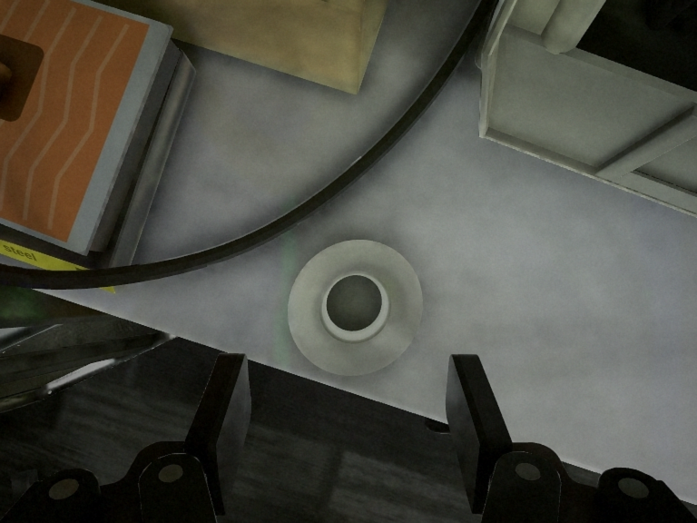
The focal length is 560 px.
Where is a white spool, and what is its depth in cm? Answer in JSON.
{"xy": [360, 355], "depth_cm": 17.6}
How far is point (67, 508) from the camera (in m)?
0.101
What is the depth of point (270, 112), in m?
0.218
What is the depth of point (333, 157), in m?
0.216
